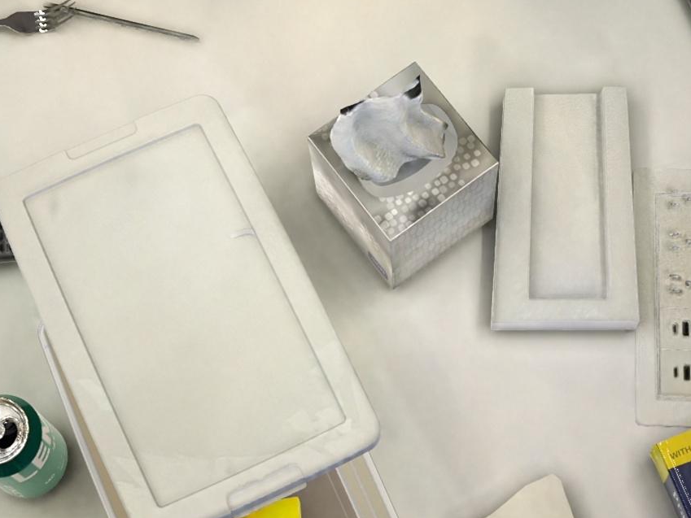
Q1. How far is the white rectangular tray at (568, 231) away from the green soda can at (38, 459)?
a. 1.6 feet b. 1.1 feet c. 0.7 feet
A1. a

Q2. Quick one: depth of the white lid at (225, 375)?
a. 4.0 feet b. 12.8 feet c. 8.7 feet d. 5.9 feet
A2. a

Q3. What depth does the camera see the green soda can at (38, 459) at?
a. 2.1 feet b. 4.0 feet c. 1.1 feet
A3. b

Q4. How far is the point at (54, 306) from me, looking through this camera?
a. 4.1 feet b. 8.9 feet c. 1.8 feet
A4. a

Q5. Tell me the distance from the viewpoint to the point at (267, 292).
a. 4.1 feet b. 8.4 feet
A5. a

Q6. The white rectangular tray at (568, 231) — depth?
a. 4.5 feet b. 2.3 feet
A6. a

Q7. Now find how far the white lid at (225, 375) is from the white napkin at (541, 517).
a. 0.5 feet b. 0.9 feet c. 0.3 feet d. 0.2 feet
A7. b

